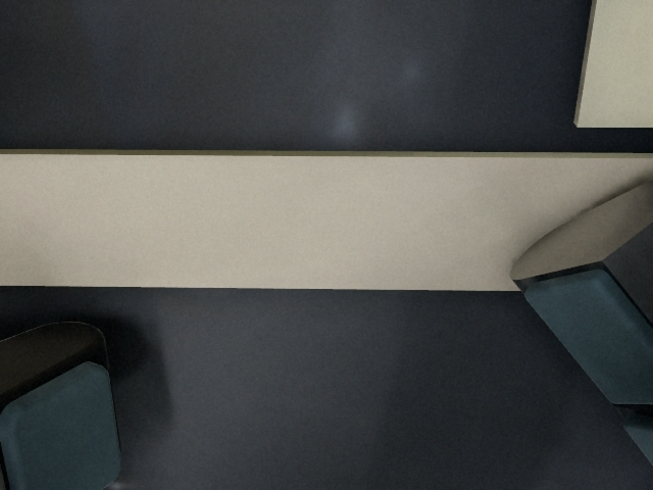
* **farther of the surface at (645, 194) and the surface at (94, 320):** the surface at (94, 320)
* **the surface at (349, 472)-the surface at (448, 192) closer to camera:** the surface at (448, 192)
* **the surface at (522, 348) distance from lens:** 141 mm
